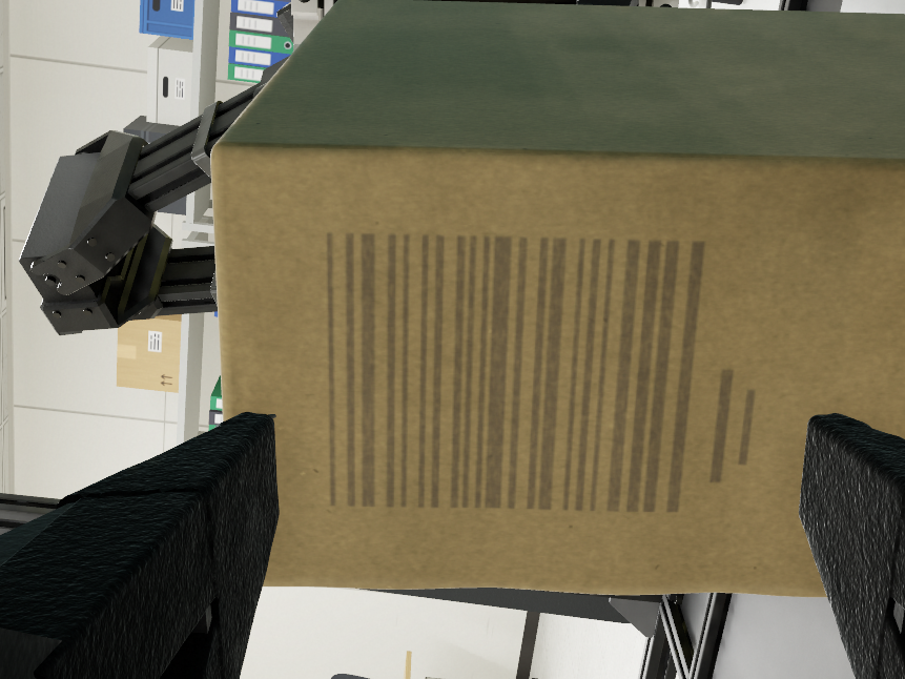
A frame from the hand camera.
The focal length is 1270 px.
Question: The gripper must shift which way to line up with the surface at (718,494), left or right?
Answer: right

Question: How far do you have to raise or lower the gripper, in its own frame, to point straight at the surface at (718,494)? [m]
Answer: down: 0.024

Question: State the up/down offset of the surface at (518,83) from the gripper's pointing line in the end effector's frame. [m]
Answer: up: 0.027

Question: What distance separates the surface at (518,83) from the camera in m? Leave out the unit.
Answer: 0.227

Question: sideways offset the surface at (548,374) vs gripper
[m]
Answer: right: 0.004

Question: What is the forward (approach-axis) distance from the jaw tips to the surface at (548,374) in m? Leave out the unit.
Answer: 0.052

